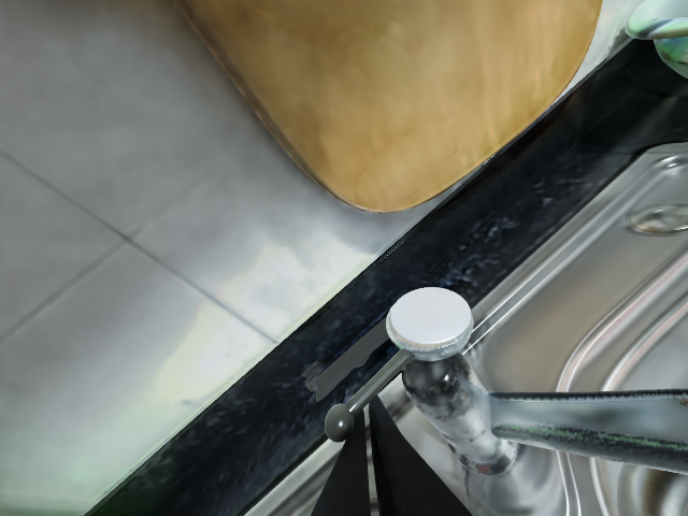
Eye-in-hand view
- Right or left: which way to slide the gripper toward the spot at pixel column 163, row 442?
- My answer: left.
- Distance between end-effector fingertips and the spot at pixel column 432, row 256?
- Approximately 18.1cm.
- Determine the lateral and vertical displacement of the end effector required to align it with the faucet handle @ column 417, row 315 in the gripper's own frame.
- The sideways and vertical offset from the gripper's axis to the faucet handle @ column 417, row 315 is 2.5cm to the right and 4.8cm up.
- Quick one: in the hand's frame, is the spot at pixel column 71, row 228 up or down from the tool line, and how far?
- In the gripper's frame, the vertical correction needed to align with the spot at pixel column 71, row 228 is 8.5cm up.
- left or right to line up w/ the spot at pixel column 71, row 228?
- My answer: left.
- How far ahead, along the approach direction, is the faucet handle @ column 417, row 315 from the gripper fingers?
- Estimated 0.6cm.
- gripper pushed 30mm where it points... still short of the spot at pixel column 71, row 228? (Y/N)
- Y
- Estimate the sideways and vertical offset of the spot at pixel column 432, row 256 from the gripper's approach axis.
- To line the gripper up with the spot at pixel column 432, row 256 in its own frame, it should move 9.1cm to the right and 4.0cm up.
